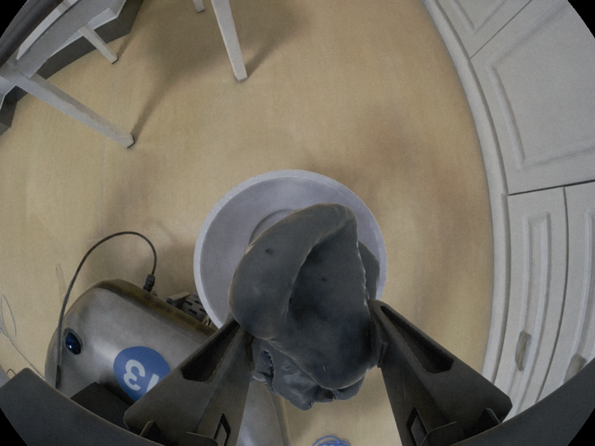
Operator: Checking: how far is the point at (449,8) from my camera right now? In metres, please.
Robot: roughly 0.427 metres
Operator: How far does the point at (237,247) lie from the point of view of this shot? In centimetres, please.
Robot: roughly 41.8 centimetres
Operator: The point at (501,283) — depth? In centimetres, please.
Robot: roughly 48.8 centimetres
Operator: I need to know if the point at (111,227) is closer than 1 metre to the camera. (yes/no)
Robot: yes
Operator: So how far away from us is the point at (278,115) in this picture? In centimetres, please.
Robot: roughly 51.4 centimetres
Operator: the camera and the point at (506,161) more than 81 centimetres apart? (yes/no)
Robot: no
